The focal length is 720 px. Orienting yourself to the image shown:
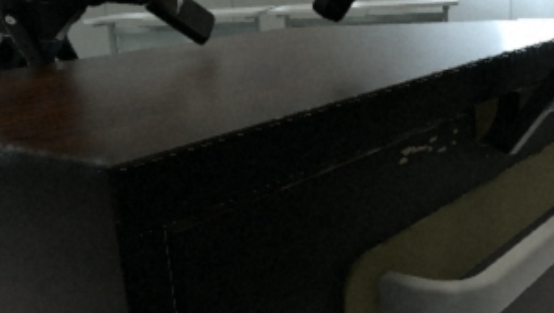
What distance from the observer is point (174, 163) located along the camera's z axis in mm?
154

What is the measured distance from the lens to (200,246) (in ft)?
0.526

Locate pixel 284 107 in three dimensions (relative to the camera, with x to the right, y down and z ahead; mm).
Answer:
(2, -13, 193)

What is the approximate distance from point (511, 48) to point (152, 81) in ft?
0.465

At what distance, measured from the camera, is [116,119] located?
0.198 metres

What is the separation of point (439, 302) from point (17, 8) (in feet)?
0.956

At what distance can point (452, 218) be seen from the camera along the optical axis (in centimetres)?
24.5

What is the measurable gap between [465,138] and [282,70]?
0.244ft

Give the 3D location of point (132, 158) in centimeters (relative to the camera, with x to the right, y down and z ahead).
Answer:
(-3.0, 0.0, 14.8)

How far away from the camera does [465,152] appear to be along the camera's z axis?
252 millimetres

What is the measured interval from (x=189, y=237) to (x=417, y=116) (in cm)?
9.8

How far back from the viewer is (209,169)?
16.1cm

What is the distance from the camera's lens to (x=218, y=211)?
6.54 inches

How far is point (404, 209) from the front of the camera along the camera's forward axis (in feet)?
0.737

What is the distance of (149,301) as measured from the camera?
15.3cm

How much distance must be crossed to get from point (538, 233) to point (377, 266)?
2.42 inches

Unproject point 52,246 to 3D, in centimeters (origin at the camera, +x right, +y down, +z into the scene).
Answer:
(-5.1, 2.0, 16.5)
